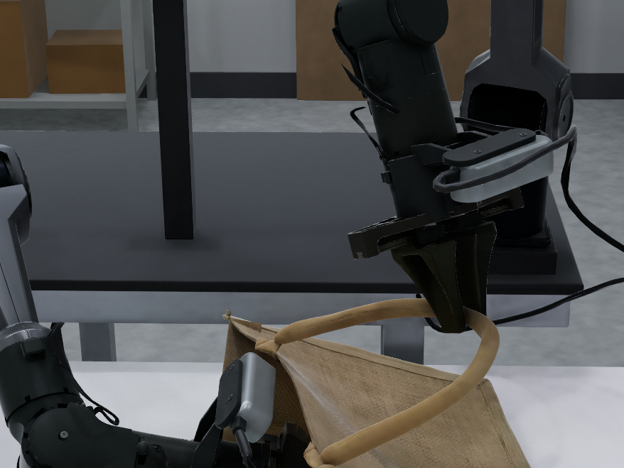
**Question:** Now find how far the spot at [397, 100] is from the spot at [266, 341]. In centimetres, please.
**Answer:** 22 cm

**Question:** What's the camera depth reading for the spot at [509, 399] (centimetres)?
**Answer:** 129 cm

**Question:** What's farther from the viewpoint: the spot at [317, 278] or the spot at [432, 436]?
**Answer:** the spot at [317, 278]

**Question:** Give me the range from the camera to the spot at [48, 172]. In centimetres, please.
**Answer:** 167 cm

**Question:** Could you check if the spot at [138, 455] is closer to the camera than 58 cm? Return a boolean.
**Answer:** false

